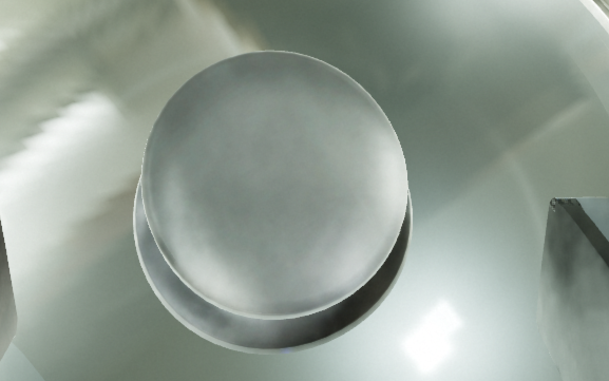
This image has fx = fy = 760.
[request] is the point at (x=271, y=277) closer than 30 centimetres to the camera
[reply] Yes
